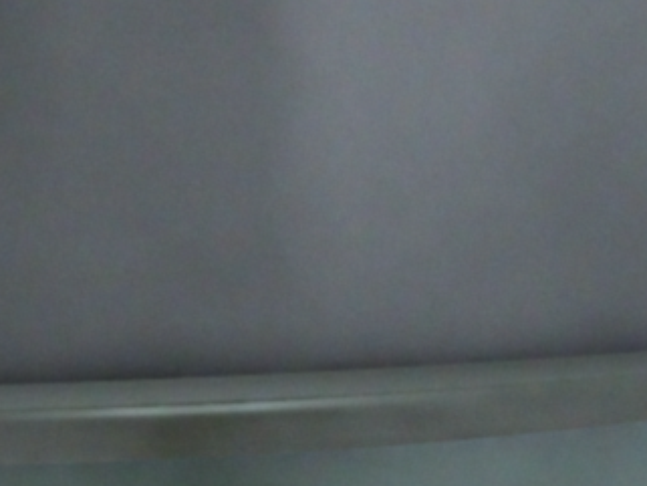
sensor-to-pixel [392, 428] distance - 9.8 centimeters
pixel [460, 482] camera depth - 10.6 centimeters
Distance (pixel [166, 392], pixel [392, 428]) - 2.9 centimeters
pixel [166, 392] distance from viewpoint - 9.3 centimeters
